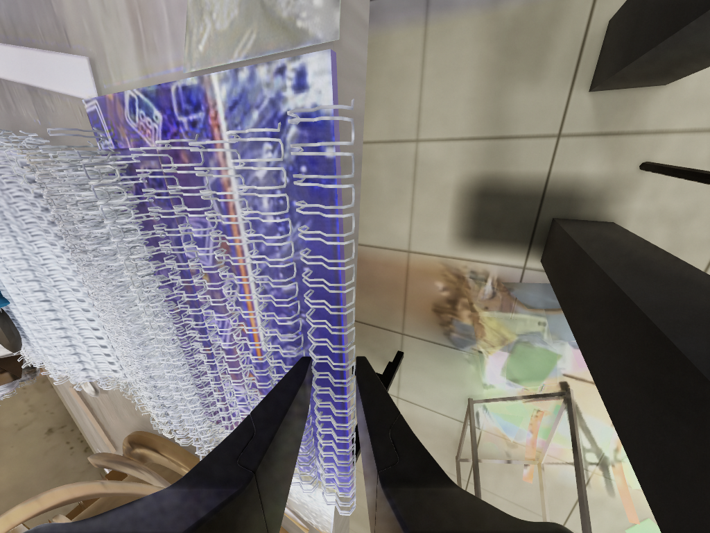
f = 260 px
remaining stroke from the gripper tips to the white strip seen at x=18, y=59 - 8.4 centimetres
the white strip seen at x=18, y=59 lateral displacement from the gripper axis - left 17.2 centimetres
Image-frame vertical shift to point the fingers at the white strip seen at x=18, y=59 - up
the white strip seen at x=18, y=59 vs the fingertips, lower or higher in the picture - higher
